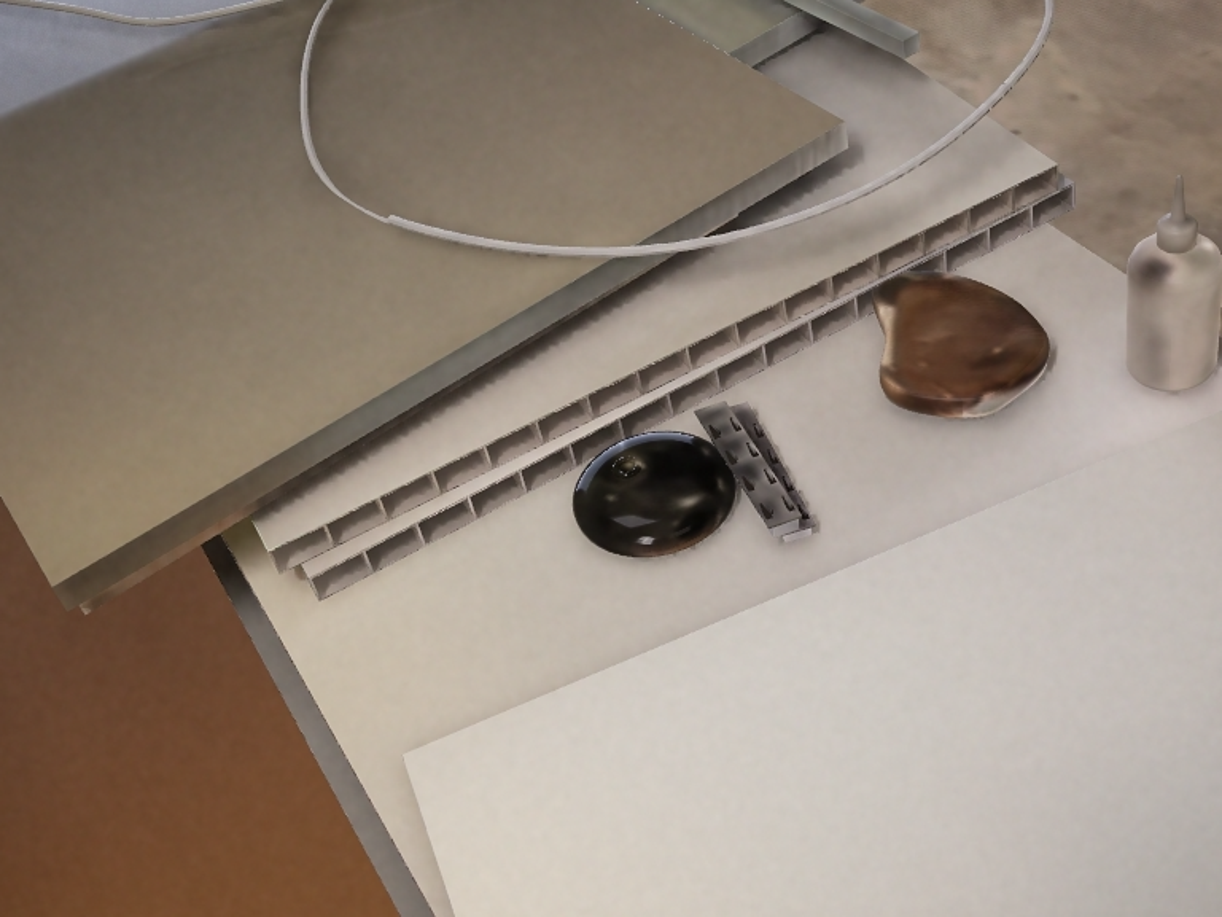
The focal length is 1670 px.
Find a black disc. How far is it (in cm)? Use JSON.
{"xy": [637, 500], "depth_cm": 84.5}
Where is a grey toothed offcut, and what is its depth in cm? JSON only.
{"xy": [766, 487], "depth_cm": 82.9}
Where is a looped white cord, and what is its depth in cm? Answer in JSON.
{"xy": [446, 234], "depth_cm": 93.1}
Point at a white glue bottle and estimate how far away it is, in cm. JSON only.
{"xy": [1175, 303], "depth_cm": 80.8}
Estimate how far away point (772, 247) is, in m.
0.941
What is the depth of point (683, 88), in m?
1.003
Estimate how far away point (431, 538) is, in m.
0.876
